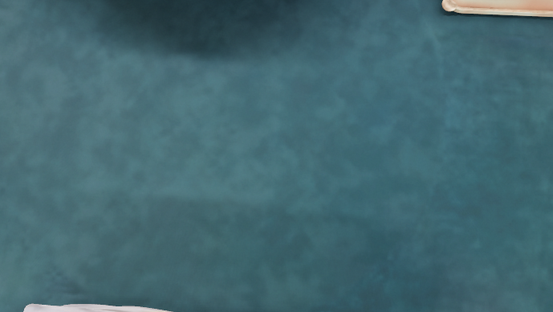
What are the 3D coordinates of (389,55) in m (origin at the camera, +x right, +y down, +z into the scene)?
(0.082, -0.073, 0.387)

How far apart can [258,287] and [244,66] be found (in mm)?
156

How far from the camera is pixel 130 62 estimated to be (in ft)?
1.25

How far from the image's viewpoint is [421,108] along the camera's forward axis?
1.239 ft

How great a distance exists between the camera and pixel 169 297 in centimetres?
34.4

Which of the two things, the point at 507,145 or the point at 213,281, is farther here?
the point at 507,145

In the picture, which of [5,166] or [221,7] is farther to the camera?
[221,7]

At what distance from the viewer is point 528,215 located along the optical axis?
14.20 inches

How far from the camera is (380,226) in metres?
0.36

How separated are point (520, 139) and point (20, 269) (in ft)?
1.16

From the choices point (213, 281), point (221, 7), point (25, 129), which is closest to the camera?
point (213, 281)

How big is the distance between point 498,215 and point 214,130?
0.20 m

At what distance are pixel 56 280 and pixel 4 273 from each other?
35 millimetres

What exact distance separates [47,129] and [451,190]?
0.28 metres

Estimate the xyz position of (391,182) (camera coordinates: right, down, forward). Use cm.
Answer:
(7.9, 1.9, 36.5)

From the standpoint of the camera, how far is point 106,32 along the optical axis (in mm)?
388

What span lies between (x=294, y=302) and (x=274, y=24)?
19.9 cm

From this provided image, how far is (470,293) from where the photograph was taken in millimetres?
348

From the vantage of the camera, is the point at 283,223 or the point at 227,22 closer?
the point at 283,223

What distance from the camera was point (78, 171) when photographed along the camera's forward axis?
36.3 cm

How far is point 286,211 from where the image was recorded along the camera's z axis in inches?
14.13

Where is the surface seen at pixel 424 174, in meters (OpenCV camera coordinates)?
(0.102, 0.013, 0.366)

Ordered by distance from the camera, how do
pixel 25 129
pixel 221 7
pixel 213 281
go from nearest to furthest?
pixel 213 281
pixel 25 129
pixel 221 7
